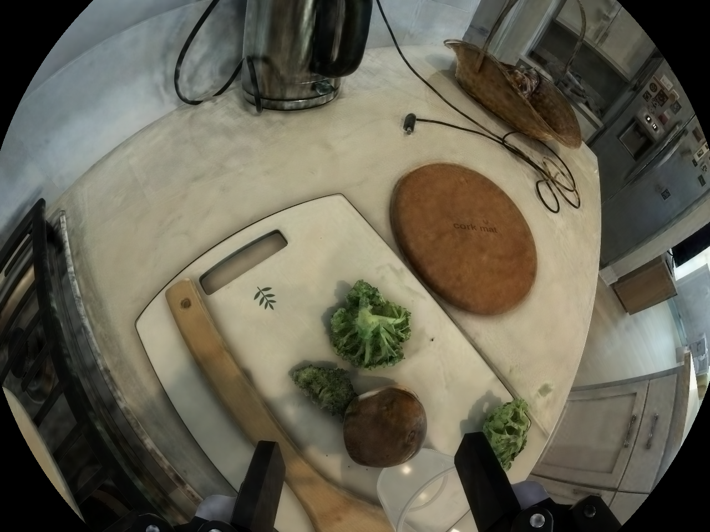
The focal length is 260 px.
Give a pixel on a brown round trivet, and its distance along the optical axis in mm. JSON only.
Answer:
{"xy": [463, 269], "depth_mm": 222}

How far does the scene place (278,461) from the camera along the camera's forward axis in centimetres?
7.2

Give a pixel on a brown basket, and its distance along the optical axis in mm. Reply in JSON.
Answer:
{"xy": [539, 118], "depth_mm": 305}

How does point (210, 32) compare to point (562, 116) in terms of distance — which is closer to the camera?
point (210, 32)

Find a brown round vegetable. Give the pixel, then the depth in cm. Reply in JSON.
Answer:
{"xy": [379, 434], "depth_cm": 11.2}

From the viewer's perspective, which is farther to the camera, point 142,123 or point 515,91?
point 515,91

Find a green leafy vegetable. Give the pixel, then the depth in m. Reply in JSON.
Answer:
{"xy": [362, 339], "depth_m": 0.154}

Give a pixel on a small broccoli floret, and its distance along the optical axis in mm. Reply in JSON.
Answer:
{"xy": [314, 378], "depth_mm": 148}

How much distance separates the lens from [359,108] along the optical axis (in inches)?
12.17

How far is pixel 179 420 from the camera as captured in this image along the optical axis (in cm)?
13.5

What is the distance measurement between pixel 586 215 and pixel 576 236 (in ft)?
0.338

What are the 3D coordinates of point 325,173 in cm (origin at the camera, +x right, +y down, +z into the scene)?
(-3.0, -9.4, 24.8)

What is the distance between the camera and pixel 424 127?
1.041ft

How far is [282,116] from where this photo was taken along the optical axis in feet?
0.908

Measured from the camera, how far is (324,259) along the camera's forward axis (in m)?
0.199

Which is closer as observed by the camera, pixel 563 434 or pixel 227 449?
pixel 227 449

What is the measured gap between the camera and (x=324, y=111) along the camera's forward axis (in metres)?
0.293

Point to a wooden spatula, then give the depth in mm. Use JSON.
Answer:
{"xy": [359, 511], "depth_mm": 120}

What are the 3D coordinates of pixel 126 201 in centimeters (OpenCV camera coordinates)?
(-24.6, -7.0, 19.4)

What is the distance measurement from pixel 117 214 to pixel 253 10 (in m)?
0.266

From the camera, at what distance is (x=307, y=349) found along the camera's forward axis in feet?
0.556

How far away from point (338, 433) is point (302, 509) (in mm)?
68

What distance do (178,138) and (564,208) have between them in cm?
58.1
